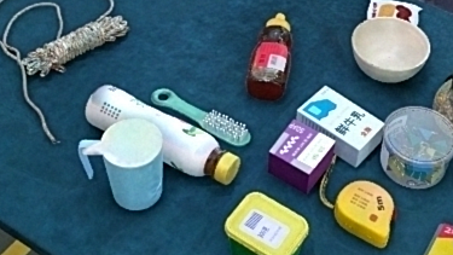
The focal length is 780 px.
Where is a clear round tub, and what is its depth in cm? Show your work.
Pixel: (428, 178)
Endpoints: (380, 160), (441, 178)
Size in pixels = sqrt((441 - 380)^2 + (178 - 160)^2) = 64 px
Actual size: about 8.5 cm
Depth = focal length * actual size / size in pixels = 780 * 8.5 / 64 = 103.6 cm
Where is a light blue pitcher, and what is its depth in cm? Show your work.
Pixel: (141, 179)
Endpoints: (111, 184), (161, 176)
Size in pixels = sqrt((161 - 111)^2 + (184 - 176)^2) = 51 px
Actual size: about 6.4 cm
Depth = focal length * actual size / size in pixels = 780 * 6.4 / 51 = 97.9 cm
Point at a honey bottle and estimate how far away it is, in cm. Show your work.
Pixel: (279, 45)
Endpoints: (250, 58), (290, 66)
Size in pixels = sqrt((290 - 250)^2 + (66 - 58)^2) = 41 px
Actual size: about 6.1 cm
Depth = focal length * actual size / size in pixels = 780 * 6.1 / 41 = 116.0 cm
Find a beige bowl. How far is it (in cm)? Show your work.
Pixel: (396, 52)
Endpoints: (353, 49), (430, 49)
Size in pixels = 430 - 353 = 77 px
Actual size: about 11.9 cm
Depth = focal length * actual size / size in pixels = 780 * 11.9 / 77 = 120.5 cm
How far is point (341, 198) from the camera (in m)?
0.992
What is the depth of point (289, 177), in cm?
103.0
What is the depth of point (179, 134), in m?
1.022
